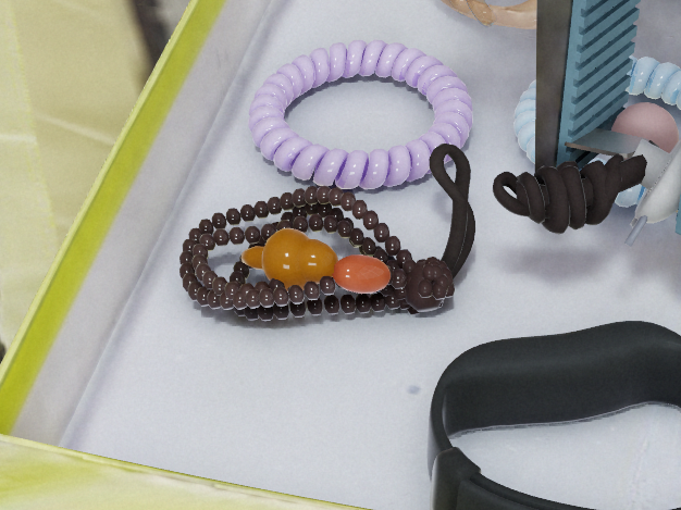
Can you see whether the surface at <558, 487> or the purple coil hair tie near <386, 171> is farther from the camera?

purple coil hair tie near <386, 171>

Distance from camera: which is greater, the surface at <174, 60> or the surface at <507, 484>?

surface at <174, 60>

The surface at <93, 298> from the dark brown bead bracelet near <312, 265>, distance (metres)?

0.047

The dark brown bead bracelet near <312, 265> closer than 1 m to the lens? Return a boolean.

true

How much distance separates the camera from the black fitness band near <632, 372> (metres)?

0.427

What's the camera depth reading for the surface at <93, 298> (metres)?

0.442

